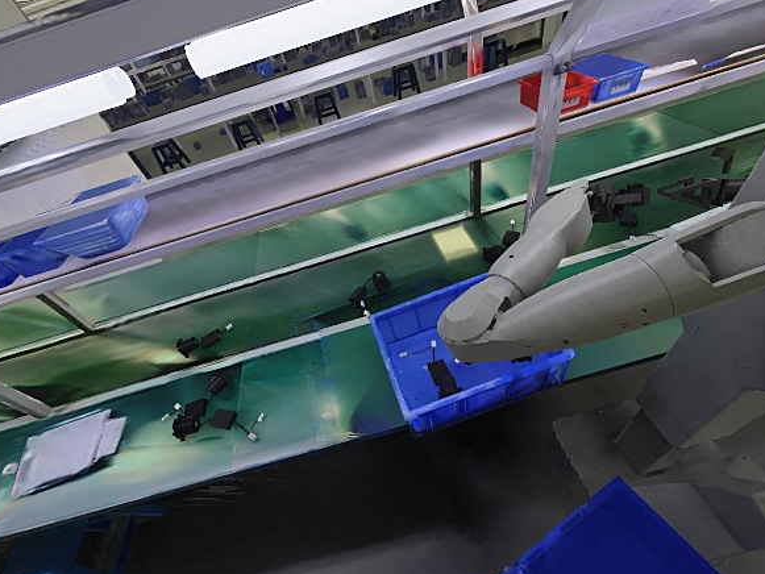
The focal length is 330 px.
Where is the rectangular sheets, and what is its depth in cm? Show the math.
Location: (78, 452)
Edges: (18, 469), (122, 432)
Size in the image = √((122 − 18)² + (469 − 432)²) = 110 px
True size ≈ 38.6 cm
Depth = focal length × true size ÷ size in the image = 330 × 38.6 ÷ 110 = 115.8 cm
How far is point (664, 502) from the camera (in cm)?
100.2
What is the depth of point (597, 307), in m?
0.51
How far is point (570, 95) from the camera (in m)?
0.88
